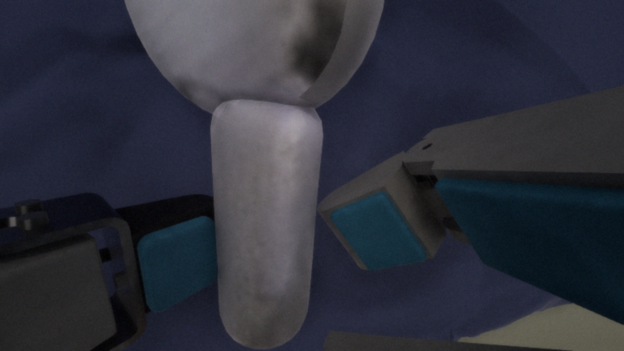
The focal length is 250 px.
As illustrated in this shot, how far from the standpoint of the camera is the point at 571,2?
8.5 centimetres

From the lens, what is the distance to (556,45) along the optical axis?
0.291ft

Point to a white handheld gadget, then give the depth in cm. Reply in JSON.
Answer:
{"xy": [223, 55], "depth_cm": 5.6}

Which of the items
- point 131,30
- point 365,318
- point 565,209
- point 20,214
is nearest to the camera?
point 565,209

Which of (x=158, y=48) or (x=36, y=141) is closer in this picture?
(x=158, y=48)

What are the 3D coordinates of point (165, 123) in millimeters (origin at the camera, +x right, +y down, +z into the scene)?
(-53, -19, 90)

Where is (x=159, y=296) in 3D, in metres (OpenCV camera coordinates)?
(-0.038, 0.030, 0.061)

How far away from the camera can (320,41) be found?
47 millimetres

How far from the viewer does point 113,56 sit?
0.083 meters

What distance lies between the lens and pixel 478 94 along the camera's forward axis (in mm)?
92

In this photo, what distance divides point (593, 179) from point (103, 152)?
12.6 centimetres

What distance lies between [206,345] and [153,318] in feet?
0.091

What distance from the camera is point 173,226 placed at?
2.46 inches

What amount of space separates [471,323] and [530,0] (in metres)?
0.140

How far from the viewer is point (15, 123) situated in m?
0.086

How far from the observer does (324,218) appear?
77mm

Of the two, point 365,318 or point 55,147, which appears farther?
point 365,318
